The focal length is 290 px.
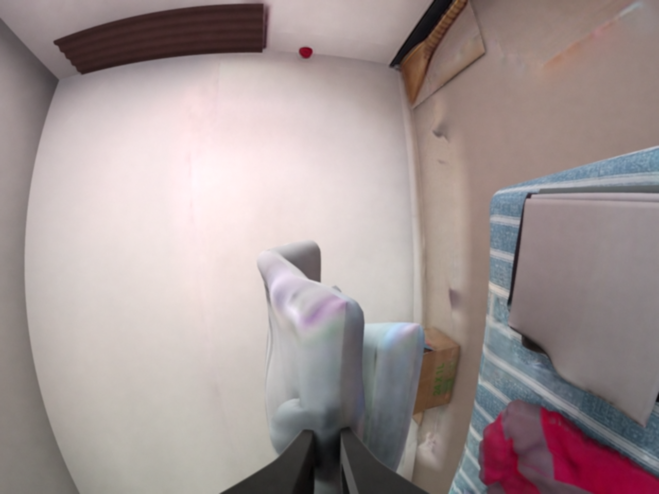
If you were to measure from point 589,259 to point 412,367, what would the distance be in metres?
0.296

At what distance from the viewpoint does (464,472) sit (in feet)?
1.827

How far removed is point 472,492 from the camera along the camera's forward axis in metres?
0.499

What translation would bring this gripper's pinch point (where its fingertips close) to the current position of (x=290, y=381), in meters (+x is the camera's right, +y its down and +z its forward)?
(-0.014, -0.019, 0.010)

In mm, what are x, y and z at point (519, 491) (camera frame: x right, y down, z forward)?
(391, 503, 343)

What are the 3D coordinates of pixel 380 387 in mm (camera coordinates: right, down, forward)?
(21, 59, 110)

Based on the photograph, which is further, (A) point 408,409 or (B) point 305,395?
(A) point 408,409

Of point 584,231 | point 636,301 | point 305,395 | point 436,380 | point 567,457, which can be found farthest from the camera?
point 436,380

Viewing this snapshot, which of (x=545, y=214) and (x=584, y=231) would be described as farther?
(x=545, y=214)

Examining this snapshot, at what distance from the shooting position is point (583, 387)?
0.734 feet

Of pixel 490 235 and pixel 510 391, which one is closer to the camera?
pixel 510 391

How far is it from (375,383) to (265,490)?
0.079 m

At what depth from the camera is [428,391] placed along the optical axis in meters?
1.301

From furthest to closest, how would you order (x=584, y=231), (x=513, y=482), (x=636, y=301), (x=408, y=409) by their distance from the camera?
(x=513, y=482) → (x=584, y=231) → (x=636, y=301) → (x=408, y=409)

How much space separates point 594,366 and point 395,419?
1.008 feet

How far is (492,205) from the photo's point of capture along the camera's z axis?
56.5cm

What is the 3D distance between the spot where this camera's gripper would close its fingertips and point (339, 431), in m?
0.010

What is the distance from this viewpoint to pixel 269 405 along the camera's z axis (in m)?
0.144

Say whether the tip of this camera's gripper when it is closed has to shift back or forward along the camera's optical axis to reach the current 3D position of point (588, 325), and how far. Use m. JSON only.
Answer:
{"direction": "forward", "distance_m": 0.141}

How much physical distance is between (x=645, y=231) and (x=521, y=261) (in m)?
0.199

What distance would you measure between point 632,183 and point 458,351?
127.1cm

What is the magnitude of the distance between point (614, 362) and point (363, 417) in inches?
12.64

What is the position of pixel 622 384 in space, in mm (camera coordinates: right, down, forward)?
(319, 150, 169)

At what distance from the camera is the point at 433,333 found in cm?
150.5

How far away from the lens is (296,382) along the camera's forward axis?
3.67 inches

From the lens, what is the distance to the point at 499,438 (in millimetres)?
388

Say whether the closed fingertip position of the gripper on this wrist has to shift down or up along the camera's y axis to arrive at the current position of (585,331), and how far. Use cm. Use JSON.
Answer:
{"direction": "down", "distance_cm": 3.0}
